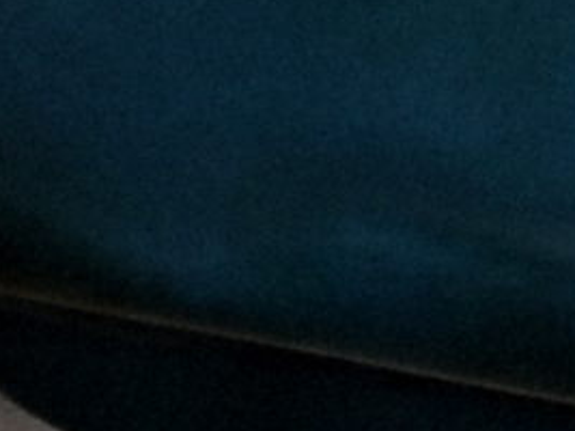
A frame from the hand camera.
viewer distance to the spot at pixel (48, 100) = 0.11 m
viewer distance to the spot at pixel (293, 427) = 0.14 m
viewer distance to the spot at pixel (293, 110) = 0.11 m
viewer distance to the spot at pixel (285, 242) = 0.10 m
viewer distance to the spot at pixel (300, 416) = 0.14 m
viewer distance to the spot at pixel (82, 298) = 0.11 m
